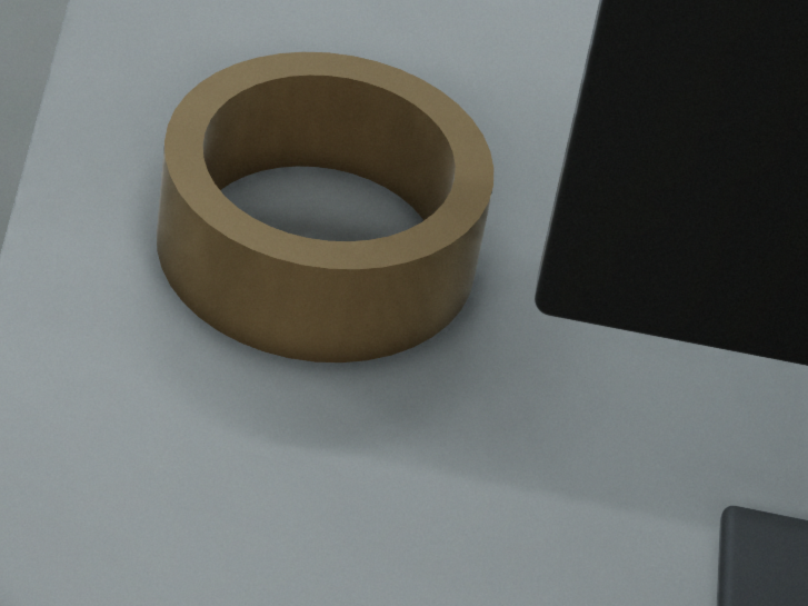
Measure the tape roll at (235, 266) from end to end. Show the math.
Real span ≈ 9.1 cm
Edge pixels: (161, 184), (484, 230)
Span in pixels = √((484 − 161)² + (230 − 184)²) = 326 px
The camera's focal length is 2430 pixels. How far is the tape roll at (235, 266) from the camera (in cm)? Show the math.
Depth = focal length × real span ÷ span in pixels = 2430 × 9.1 ÷ 326 = 67.8 cm
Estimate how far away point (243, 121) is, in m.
0.720
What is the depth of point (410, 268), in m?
0.660
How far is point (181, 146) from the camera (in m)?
0.691
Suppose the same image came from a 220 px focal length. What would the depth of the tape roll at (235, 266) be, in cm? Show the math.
Depth = focal length × real span ÷ span in pixels = 220 × 9.1 ÷ 326 = 6.1 cm
